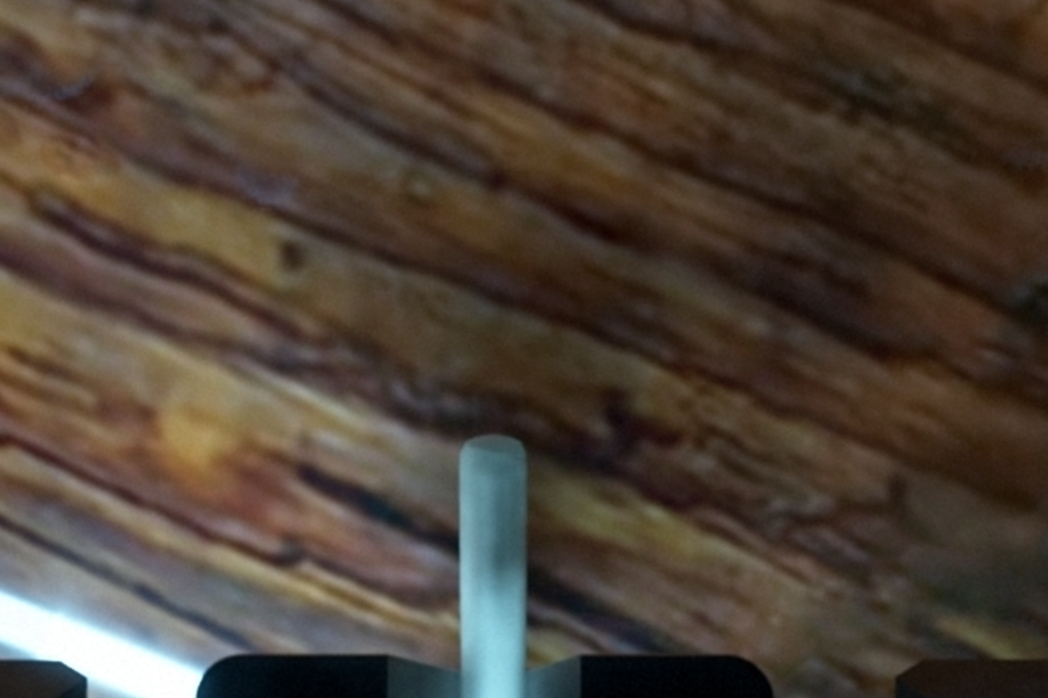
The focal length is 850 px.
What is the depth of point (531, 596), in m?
0.22
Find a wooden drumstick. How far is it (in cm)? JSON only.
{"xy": [500, 590], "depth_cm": 17.9}
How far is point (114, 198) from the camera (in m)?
0.20
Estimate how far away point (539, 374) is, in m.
0.20
